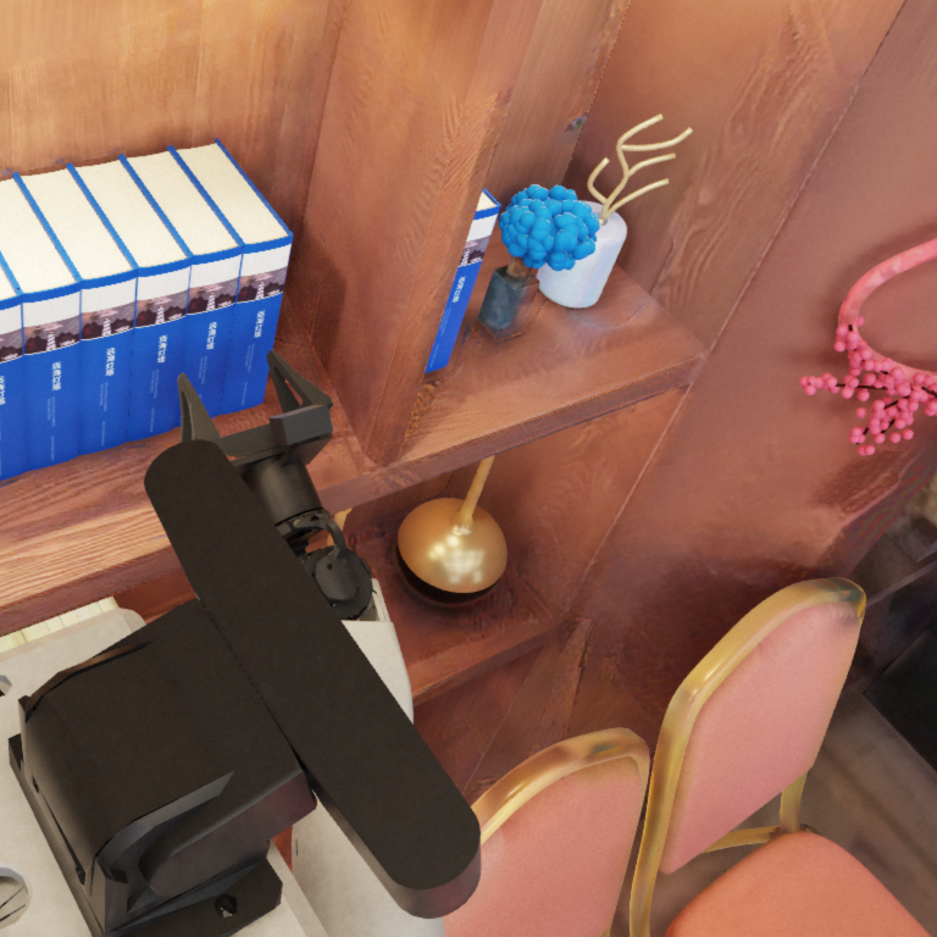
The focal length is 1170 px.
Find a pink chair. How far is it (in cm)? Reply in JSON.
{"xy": [768, 666], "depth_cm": 152.3}
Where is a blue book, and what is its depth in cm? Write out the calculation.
Pixel: (194, 209)
Edge pixels: (167, 146), (226, 364)
Span in the image = √((226 − 167)² + (364 − 146)²) = 226 px
Actual span ≈ 20.8 cm
Depth = focal length × actual span / span in the image = 1170 × 20.8 / 226 = 107.7 cm
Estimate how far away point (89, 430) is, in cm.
107.5
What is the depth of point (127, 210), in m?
1.015
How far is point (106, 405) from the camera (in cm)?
106.1
